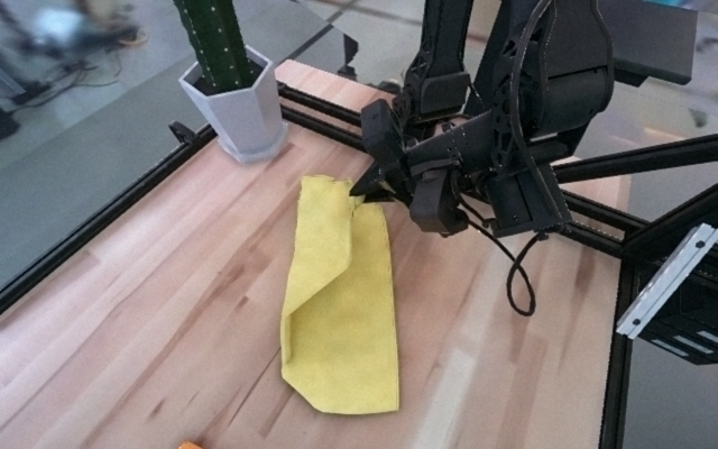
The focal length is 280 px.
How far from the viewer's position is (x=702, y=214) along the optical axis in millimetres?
311

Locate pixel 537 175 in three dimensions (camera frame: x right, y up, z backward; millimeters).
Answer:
(147, 40, -230)

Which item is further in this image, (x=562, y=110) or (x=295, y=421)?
(x=295, y=421)

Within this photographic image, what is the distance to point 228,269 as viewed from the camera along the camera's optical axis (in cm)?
41.3

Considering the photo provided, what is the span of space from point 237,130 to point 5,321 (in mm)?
407

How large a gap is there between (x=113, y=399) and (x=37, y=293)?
0.211 meters

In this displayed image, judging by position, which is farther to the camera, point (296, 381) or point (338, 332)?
point (338, 332)

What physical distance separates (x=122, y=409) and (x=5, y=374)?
0.167 m

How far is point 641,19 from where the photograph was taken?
667mm

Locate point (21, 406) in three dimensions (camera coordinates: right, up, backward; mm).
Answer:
(-396, -214, -329)

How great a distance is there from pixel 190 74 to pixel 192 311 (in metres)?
0.354

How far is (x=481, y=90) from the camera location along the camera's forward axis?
816mm

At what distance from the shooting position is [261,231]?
446 millimetres

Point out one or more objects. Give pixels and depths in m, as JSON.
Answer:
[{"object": "green cactus", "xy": [226, 99], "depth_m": 0.405}, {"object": "yellow towel", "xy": [329, 304], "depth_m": 0.374}]

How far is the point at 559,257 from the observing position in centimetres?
41.5

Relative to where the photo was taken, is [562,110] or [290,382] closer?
[562,110]

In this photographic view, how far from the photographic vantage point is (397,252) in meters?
0.424

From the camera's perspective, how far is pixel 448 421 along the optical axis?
316mm
